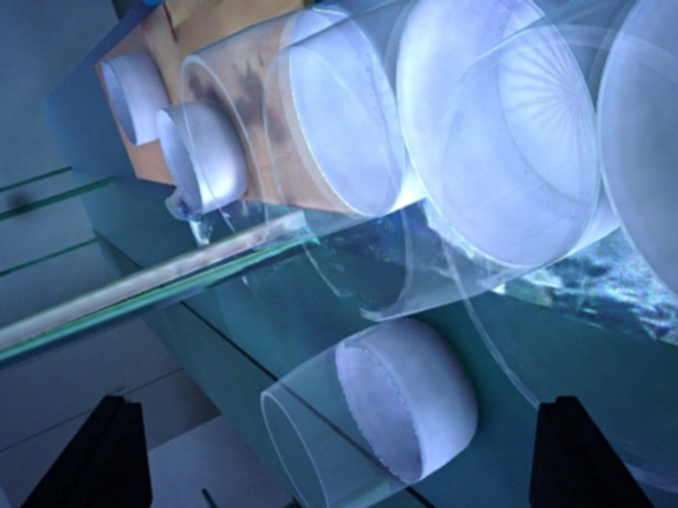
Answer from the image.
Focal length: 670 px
farther from lens, the rounded container at (410, 425) or pixel (198, 193) = pixel (198, 193)
distance from pixel (198, 193) to the rounded container at (410, 425) = 22.7 inches
spatial distance pixel (243, 427) to pixel (460, 380) = 55.2 inches
pixel (143, 281) distance from pixel (575, 439) = 29.0 inches
